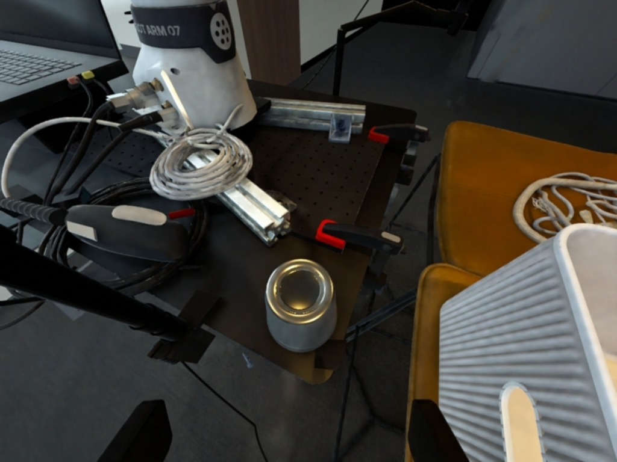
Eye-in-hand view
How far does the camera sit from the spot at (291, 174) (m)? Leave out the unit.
0.358
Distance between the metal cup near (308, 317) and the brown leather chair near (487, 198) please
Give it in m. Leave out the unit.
0.448
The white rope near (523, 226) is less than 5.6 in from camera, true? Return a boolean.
False
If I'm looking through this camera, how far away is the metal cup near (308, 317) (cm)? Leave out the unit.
16.1
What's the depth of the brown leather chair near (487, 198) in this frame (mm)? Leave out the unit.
411
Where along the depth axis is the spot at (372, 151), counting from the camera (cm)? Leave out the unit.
39.8
